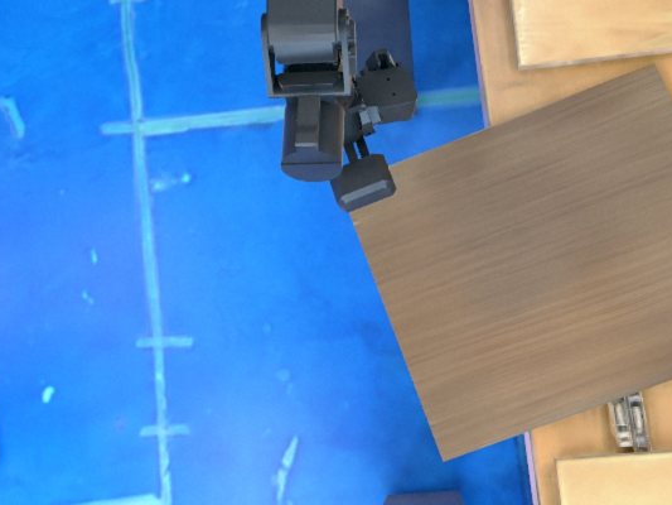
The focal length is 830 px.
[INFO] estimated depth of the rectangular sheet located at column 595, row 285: 100 cm
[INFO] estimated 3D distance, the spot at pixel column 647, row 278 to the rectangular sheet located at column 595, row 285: 6 cm
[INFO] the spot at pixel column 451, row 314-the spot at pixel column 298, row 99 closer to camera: the spot at pixel column 298, row 99
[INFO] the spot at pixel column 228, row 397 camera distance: 168 cm
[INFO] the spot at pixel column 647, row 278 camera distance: 100 cm
